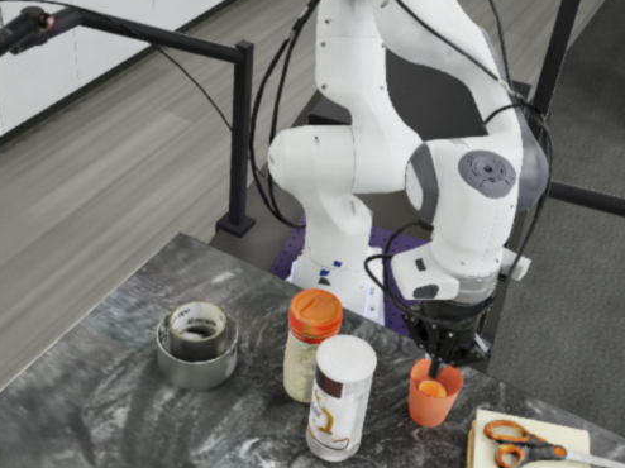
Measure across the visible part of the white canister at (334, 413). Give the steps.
Physical size ≈ 7.4 cm
Edges: (310, 409), (364, 419)
Apparent size = √((364 - 310)² + (419 - 409)²) = 55 px
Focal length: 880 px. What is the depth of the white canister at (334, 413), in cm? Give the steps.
Distance from the camera = focal length · physical size / apparent size = 880 · 7.4 / 55 = 118.4 cm
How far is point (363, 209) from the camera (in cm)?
149.8
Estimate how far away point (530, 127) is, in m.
1.368
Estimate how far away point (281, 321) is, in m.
1.420
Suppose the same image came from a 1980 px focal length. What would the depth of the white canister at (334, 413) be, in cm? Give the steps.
Distance from the camera = focal length · physical size / apparent size = 1980 · 7.4 / 55 = 266.4 cm
